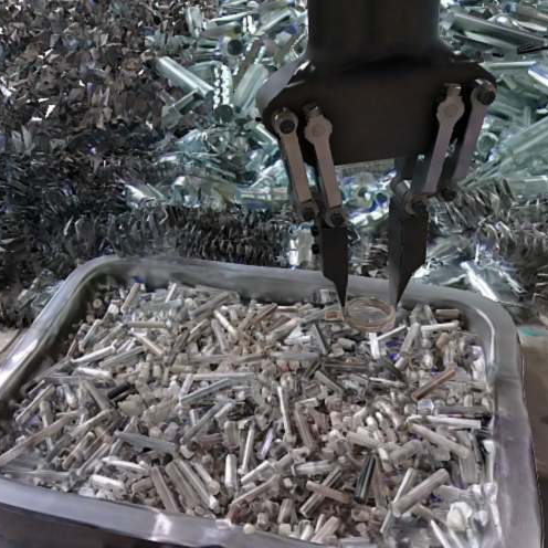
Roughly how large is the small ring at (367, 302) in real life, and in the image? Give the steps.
True size ≈ 2.3 cm
Opposite edges: (345, 313), (395, 316)
Apparent size = √((395 - 345)² + (316 - 313)²) = 50 px
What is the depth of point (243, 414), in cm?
30.6
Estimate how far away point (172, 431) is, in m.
0.288
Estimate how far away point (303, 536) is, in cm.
24.3
